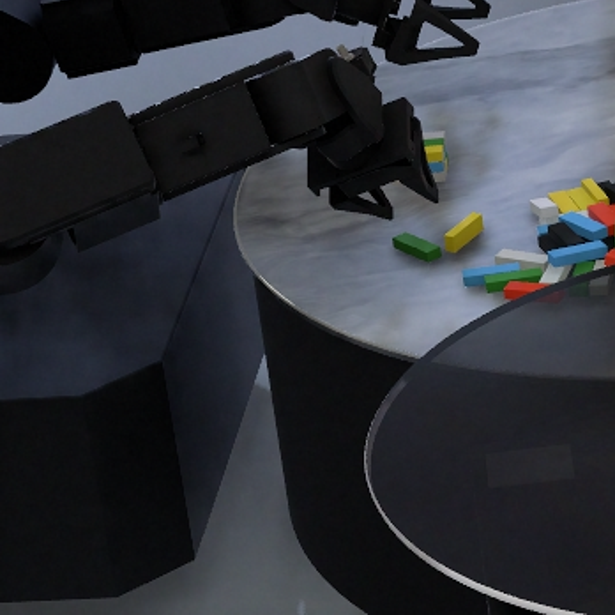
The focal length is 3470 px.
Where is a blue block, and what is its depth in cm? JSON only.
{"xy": [591, 250], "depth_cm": 306.6}
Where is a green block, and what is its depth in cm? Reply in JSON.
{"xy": [419, 248], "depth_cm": 312.9}
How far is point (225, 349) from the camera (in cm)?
339.9
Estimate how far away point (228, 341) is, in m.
3.42
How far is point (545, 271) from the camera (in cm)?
307.8
